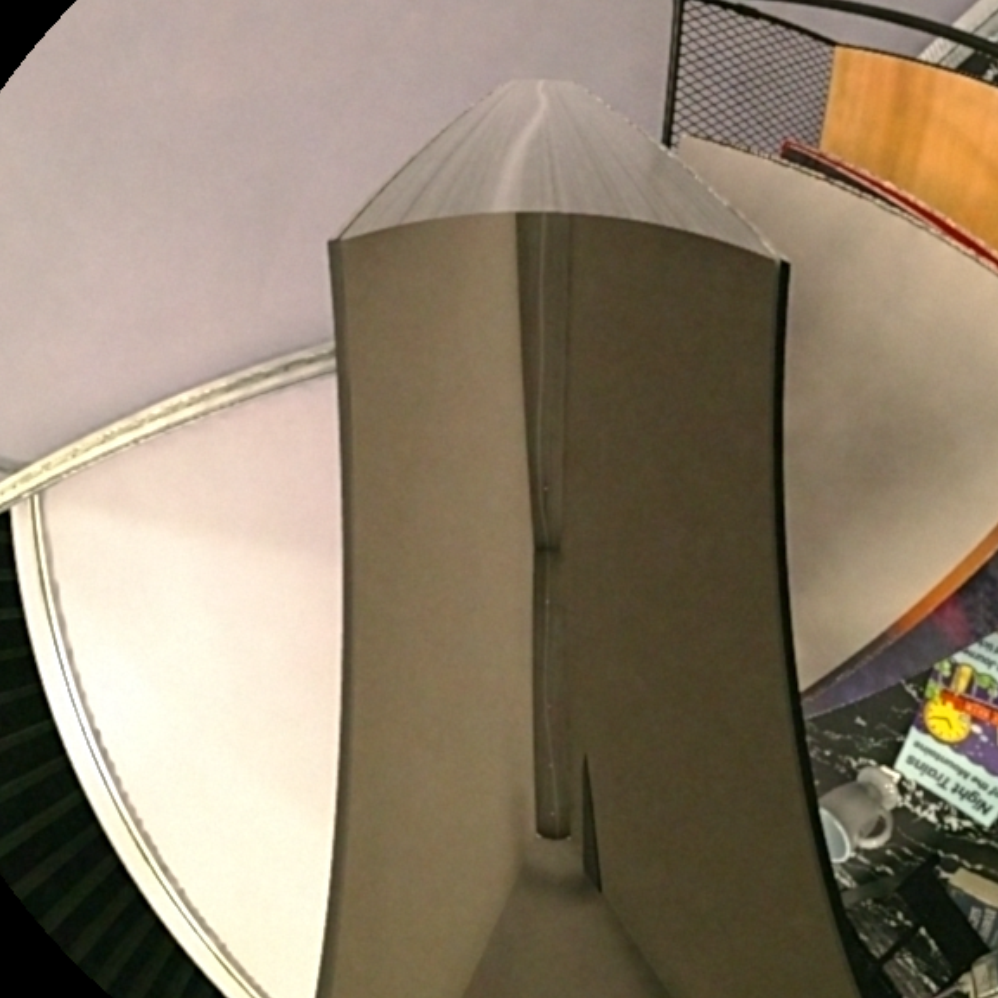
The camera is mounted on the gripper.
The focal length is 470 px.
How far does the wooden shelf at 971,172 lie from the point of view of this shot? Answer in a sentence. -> The camera is 9 centimeters from the wooden shelf at 971,172.
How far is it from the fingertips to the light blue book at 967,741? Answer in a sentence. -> The light blue book at 967,741 is 42 centimeters away.
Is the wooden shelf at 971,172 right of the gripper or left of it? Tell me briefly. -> Should be right.
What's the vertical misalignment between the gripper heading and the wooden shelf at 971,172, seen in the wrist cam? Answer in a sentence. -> Nudge it 17 centimeters up.
